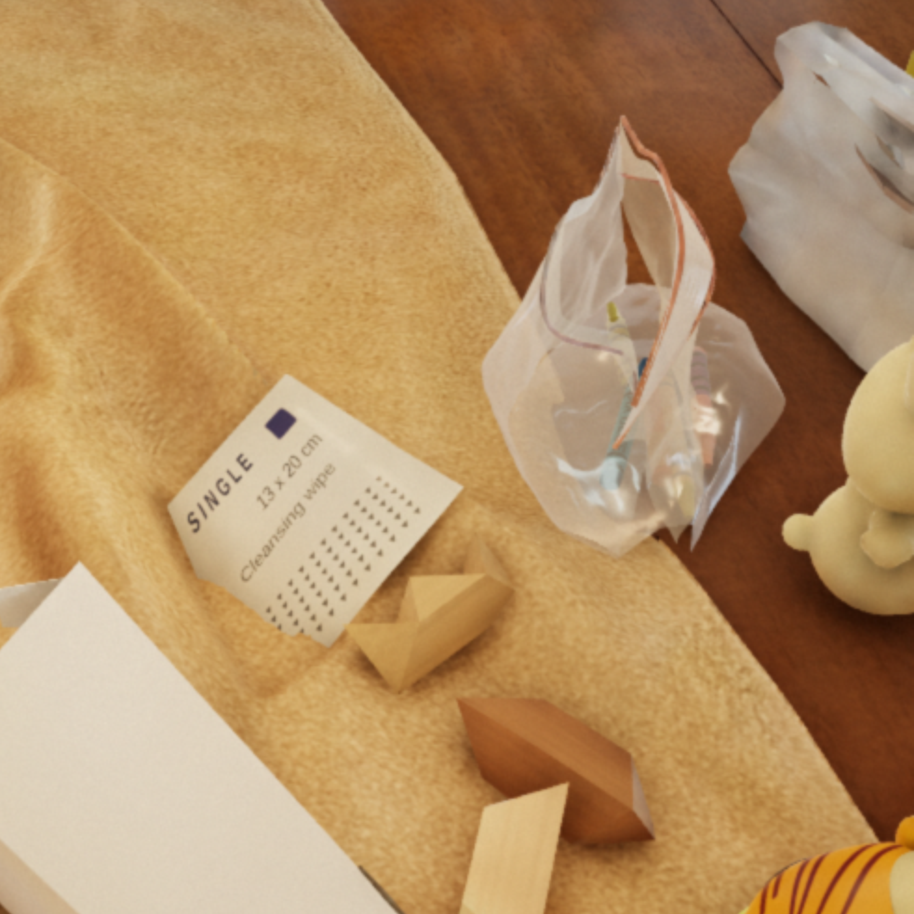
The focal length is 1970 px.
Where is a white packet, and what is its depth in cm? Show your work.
Pixel: (306, 507)
Edges: (232, 595), (372, 429)
Size in pixels = sqrt((372 - 232)^2 + (595 - 429)^2) = 217 px
True size: about 7.4 cm
Distance = focal length * true size / size in pixels = 1970 * 7.4 / 217 = 67.2 cm
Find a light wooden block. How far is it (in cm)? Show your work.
Pixel: (507, 833)
Edges: (471, 862), (550, 878)
Size in pixels = sqrt((550 - 471)^2 + (878 - 862)^2) = 81 px
True size: about 2.2 cm
Distance = focal length * true size / size in pixels = 1970 * 2.2 / 81 = 53.5 cm
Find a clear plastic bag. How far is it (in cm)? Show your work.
Pixel: (598, 434)
Edges: (549, 519), (711, 249)
Size in pixels = sqrt((711 - 549)^2 + (519 - 249)^2) = 315 px
True size: about 10.8 cm
Distance = focal length * true size / size in pixels = 1970 * 10.8 / 315 = 67.5 cm
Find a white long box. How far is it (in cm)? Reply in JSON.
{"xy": [129, 831], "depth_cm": 50.1}
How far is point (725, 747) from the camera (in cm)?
60.0
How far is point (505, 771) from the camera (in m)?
0.581
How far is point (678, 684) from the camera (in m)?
0.616
